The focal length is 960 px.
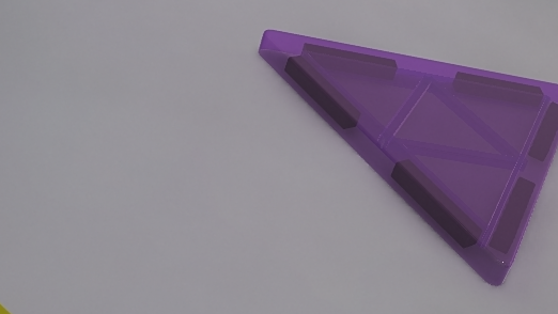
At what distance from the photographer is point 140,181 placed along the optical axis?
0.153 meters

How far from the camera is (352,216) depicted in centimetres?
16.0

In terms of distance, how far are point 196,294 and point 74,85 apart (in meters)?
0.051

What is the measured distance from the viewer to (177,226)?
14.7 centimetres

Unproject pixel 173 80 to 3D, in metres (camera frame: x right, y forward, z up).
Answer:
(-0.019, 0.178, 0.014)

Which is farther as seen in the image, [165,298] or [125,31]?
[125,31]

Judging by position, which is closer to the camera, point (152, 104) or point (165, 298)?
point (165, 298)

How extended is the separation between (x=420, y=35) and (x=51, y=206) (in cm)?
10.6

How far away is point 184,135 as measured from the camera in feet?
0.544

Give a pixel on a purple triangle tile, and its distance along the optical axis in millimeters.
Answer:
(449, 153), 174 millimeters

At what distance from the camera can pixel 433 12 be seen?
231mm

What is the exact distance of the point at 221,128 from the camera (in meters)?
0.170

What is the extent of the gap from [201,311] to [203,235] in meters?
0.016

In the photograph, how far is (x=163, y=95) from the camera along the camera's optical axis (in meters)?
0.174

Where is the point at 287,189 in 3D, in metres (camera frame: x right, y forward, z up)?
(0.001, 0.161, -0.005)

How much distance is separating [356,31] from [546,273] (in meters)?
0.076

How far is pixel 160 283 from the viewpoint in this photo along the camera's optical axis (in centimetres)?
13.7
